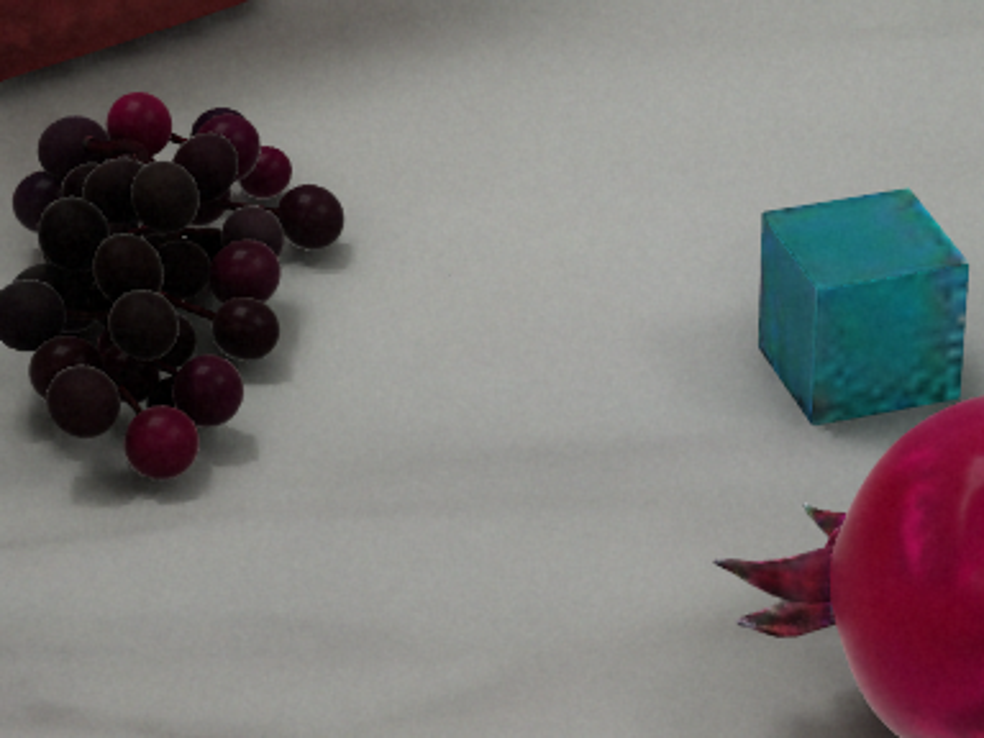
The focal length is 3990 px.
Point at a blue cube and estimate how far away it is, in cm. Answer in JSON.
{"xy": [849, 303], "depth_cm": 98.3}
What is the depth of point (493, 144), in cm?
112.4
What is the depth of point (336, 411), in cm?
100.4
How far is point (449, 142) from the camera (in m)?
1.125
